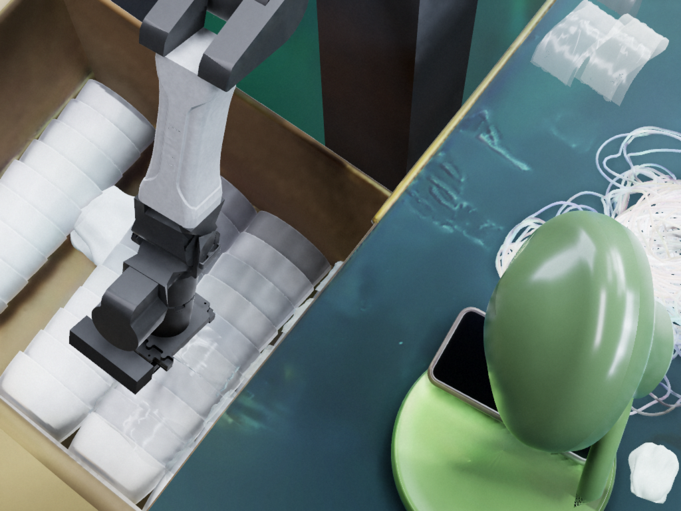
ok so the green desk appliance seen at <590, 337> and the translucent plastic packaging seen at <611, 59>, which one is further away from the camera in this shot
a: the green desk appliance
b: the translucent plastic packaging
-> b
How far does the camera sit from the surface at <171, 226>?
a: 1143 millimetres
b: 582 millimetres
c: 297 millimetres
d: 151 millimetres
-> a
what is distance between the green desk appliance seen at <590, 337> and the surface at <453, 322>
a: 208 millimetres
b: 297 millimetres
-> b
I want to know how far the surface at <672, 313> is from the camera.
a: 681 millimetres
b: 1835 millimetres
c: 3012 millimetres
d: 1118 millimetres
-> d
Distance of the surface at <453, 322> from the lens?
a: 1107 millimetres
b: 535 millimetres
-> a
